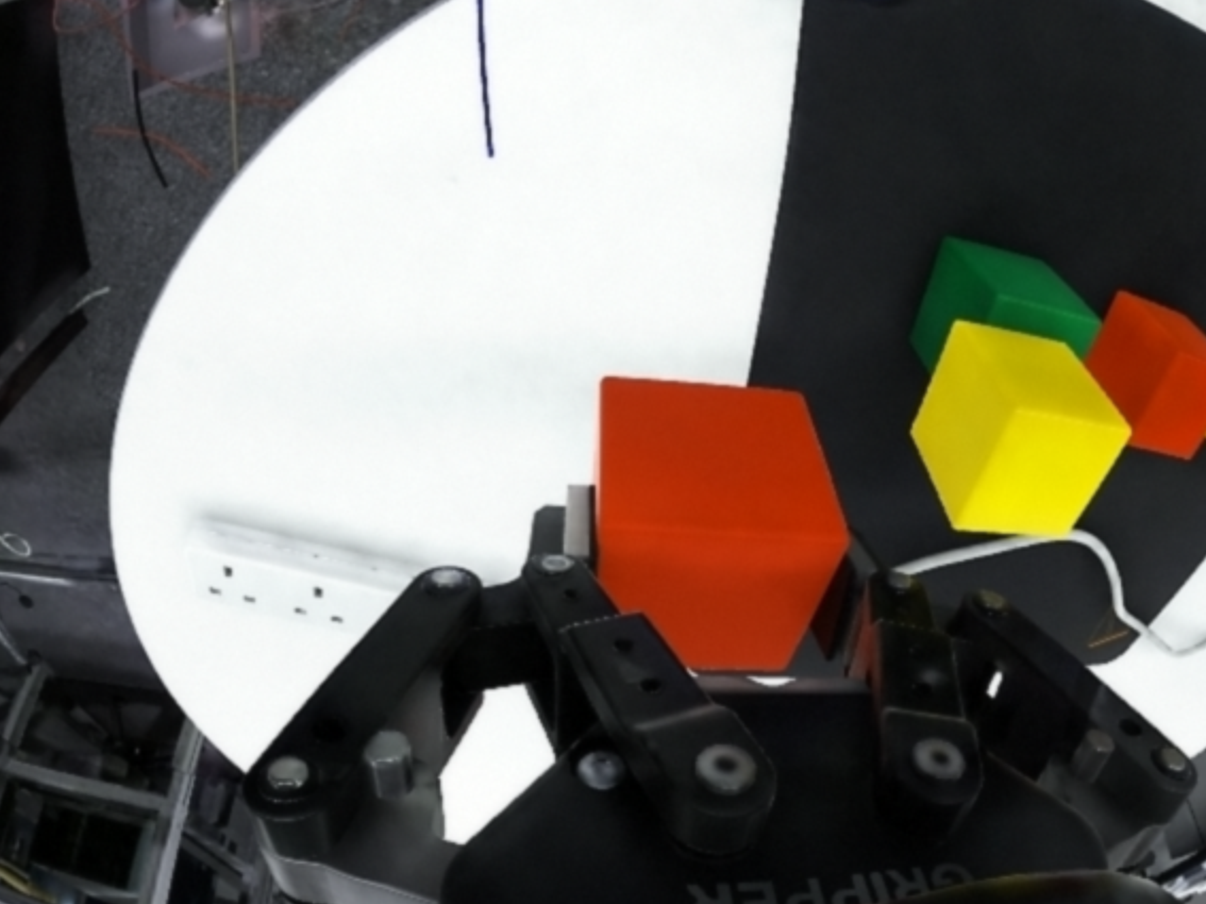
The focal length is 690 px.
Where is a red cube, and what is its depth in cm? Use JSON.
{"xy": [690, 543], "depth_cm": 12.9}
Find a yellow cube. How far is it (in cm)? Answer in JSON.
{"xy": [1024, 434], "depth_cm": 17.0}
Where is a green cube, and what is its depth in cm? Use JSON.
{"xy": [987, 275], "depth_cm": 19.9}
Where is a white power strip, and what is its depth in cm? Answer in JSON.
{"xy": [262, 560], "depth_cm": 34.1}
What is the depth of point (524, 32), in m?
0.177
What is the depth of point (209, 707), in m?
0.519
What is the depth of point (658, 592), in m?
0.141
